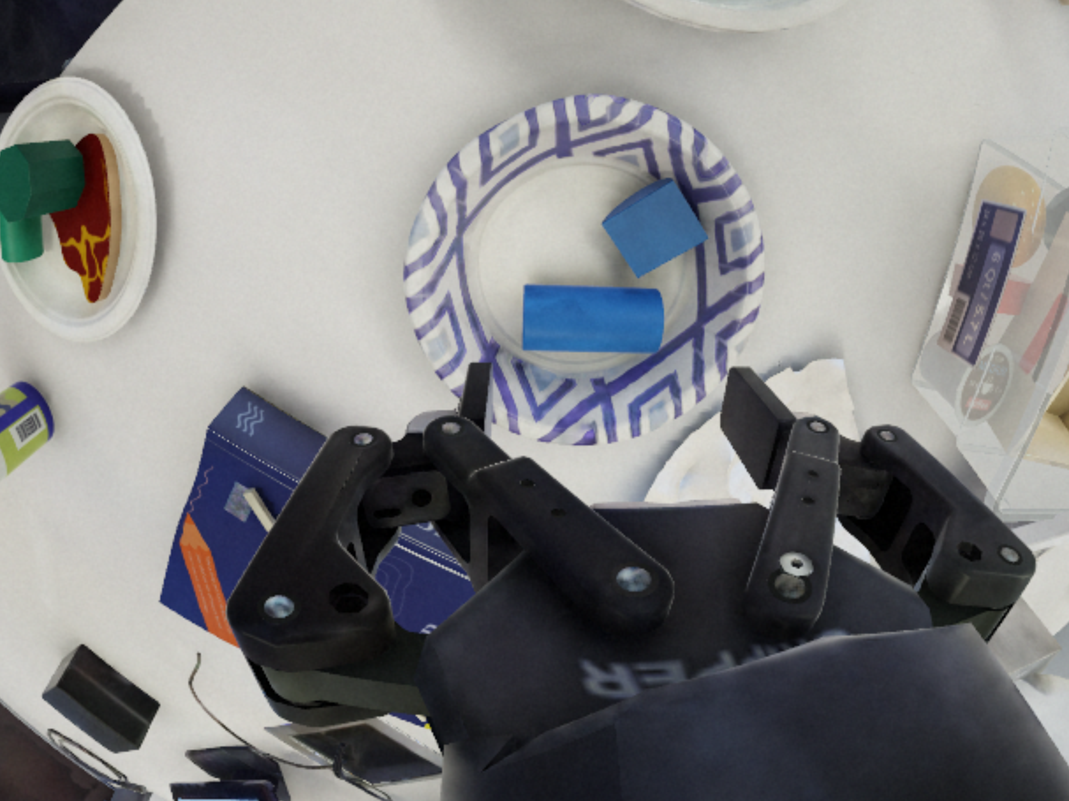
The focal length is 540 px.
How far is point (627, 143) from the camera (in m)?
0.21
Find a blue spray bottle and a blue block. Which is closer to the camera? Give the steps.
Blue spray bottle: pixel (20, 433), depth ≈ 24.9 cm
Blue block: pixel (638, 310), depth ≈ 22.4 cm
Compare the depths: 22.4 < 24.9
Closer to the camera: blue block
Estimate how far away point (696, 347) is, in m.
0.23
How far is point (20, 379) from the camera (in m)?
0.28
